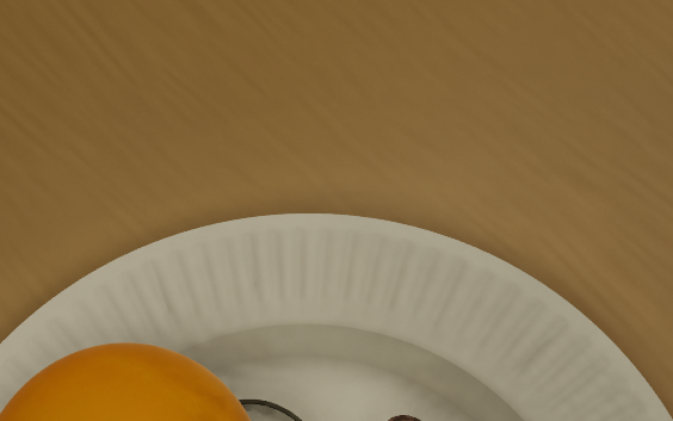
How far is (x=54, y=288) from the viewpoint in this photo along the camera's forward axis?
1.109ft

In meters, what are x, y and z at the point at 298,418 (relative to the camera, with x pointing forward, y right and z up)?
(0.319, -0.011, -0.061)

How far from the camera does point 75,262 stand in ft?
1.121

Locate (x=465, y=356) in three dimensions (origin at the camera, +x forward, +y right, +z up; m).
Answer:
(0.318, 0.038, -0.042)

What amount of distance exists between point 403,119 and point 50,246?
12.3 centimetres

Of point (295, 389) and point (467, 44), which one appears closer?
point (295, 389)

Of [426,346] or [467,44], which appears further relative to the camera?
[467,44]

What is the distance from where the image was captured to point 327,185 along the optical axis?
35.6 cm

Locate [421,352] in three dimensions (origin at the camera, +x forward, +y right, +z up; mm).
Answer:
(321, 25, -42)

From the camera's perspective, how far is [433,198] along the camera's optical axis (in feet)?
1.166

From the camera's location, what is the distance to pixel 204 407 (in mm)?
264

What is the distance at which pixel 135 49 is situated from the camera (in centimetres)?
37.4

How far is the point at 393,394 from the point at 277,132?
0.314ft

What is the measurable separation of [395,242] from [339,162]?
0.046m

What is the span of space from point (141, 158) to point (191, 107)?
24 millimetres

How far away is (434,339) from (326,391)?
0.037 metres

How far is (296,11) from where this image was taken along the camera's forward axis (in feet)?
1.254

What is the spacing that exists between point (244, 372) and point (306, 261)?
0.039m

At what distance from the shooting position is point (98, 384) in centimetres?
26.1

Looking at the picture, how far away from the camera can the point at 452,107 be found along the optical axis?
36.9cm
